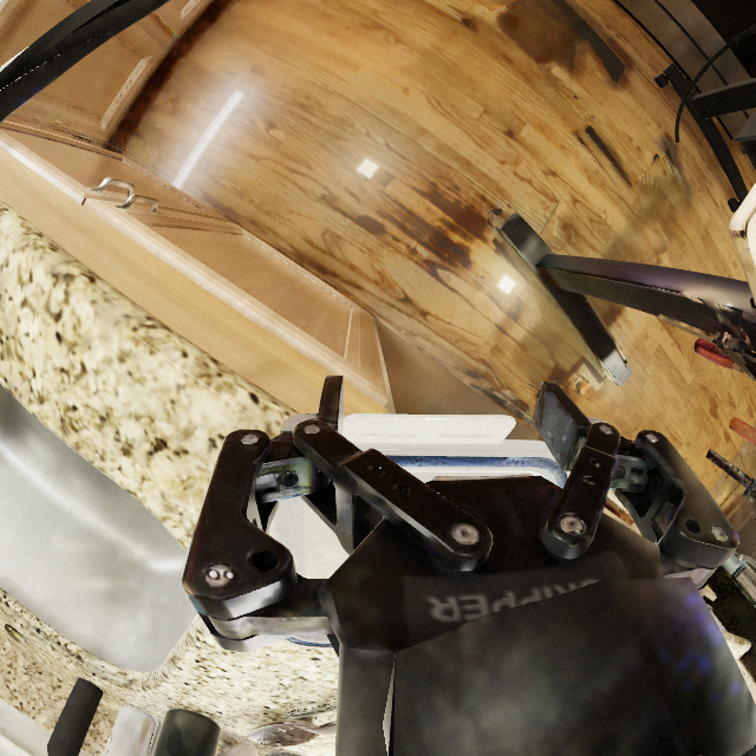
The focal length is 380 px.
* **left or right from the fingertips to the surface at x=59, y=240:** left
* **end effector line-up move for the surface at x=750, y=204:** right: 30.3 centimeters, up: 12.9 centimeters
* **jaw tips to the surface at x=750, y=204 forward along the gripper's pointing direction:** 8.6 centimeters
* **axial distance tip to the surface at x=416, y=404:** 26.3 centimeters
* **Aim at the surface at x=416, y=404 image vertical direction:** down
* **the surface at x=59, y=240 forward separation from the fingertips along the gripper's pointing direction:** 8.6 centimeters
